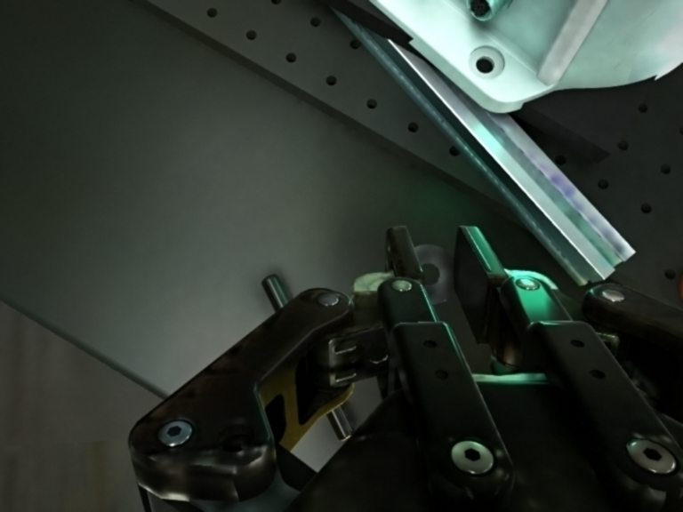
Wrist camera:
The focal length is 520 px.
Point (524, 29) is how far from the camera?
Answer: Around 22.5 cm.
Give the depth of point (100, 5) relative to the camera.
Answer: Around 30.0 cm.
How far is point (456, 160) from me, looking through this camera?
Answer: Around 27.4 cm.
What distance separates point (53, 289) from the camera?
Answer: Around 27.1 cm.
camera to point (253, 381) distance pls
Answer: Around 9.5 cm.
